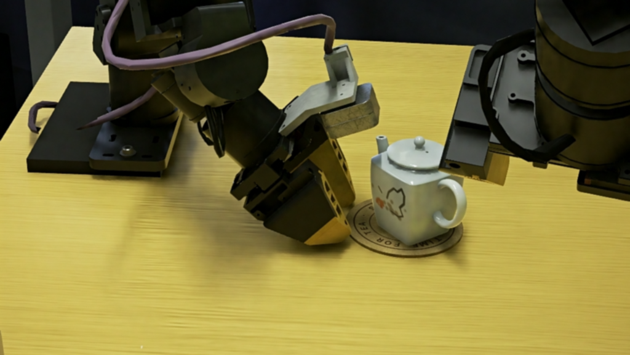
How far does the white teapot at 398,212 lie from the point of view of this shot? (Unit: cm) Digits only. 90.0
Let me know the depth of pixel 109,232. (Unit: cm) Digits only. 92.8
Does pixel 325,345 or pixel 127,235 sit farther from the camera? pixel 127,235
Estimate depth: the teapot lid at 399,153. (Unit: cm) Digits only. 89.7
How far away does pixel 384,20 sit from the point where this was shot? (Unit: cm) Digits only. 196.6
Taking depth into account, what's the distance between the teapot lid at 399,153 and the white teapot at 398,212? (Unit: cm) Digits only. 4.8
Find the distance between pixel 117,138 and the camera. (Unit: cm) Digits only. 103.6
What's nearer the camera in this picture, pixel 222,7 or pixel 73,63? pixel 222,7
